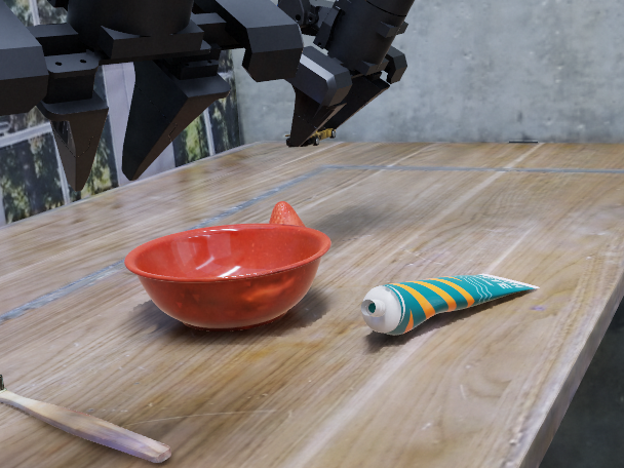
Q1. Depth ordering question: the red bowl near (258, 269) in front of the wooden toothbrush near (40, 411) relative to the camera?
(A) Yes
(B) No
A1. (B)

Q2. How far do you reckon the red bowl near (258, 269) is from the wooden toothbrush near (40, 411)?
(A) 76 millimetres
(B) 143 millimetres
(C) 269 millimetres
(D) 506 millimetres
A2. (C)

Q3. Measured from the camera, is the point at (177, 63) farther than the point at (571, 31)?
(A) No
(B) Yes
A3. (A)

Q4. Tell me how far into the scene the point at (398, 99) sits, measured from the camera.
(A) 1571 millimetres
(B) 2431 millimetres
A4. (A)

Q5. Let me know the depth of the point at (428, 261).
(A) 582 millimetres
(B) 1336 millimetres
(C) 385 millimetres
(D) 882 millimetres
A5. (D)

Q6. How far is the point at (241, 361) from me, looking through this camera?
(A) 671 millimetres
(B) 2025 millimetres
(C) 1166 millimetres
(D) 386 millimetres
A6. (A)

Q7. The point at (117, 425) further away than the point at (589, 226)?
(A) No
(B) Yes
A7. (A)

